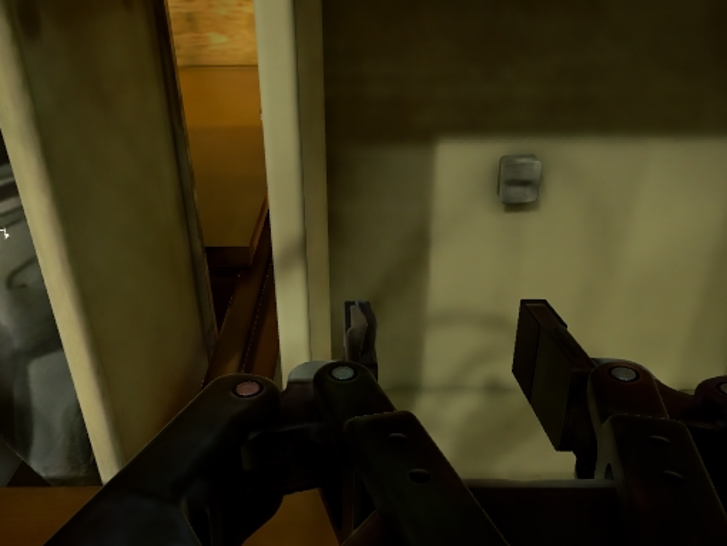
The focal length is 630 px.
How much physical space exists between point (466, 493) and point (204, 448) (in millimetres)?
42

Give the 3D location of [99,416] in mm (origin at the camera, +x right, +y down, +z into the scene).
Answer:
(-111, 61, 257)

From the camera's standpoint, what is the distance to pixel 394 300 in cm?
43.3

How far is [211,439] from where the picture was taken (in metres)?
0.101

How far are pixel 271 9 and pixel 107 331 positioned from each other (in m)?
0.146

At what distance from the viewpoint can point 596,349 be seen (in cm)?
45.4

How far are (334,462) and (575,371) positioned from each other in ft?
0.176

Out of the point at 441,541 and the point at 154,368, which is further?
the point at 154,368

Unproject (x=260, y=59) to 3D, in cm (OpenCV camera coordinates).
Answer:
(-3.2, -6.6, 19.5)

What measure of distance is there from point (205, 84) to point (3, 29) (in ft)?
2.661

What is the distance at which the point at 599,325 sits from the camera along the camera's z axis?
445mm

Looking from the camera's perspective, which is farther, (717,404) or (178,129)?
(178,129)

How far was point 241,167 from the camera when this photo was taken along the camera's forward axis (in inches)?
24.04

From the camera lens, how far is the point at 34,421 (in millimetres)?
300

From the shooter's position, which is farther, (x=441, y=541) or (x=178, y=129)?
(x=178, y=129)

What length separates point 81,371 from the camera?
24.7 cm

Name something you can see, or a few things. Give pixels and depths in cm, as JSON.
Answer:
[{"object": "small block", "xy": [522, 188], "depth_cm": 38.0}]

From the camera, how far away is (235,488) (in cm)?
11.7
